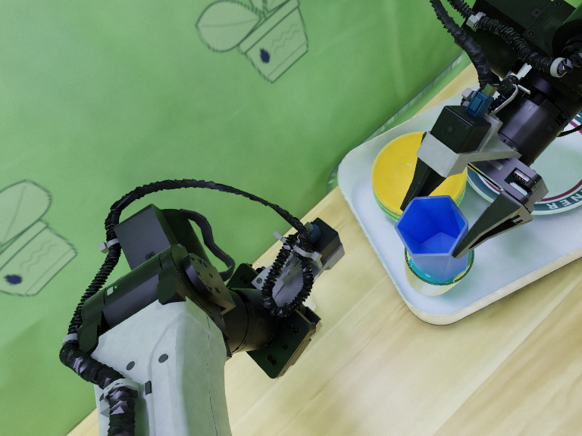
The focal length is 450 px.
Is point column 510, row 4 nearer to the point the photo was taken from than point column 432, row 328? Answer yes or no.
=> Yes.
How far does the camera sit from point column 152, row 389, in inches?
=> Roughly 8.5 inches.
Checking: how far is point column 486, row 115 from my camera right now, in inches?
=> Point column 486, row 115 sits about 13.0 inches away.
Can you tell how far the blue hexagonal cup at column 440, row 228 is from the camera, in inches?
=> It's about 19.4 inches away.
